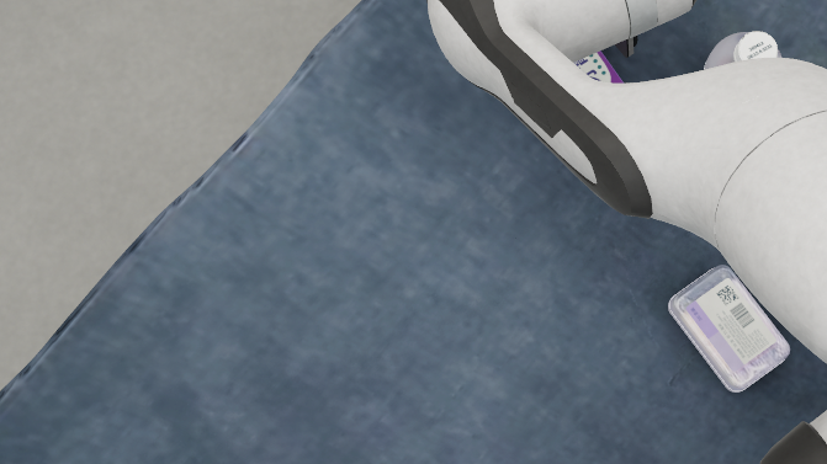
**Question:** the clear plastic box @ (729, 335) how wide
(in meters)
**Answer:** 0.06

**Question:** Actual length of the clear plastic box @ (729, 335), please. (in meters)
**Answer:** 0.09

**Question:** Tell me the distance between the camera and the clear plastic box @ (729, 335). (in meters)
**Answer:** 1.24

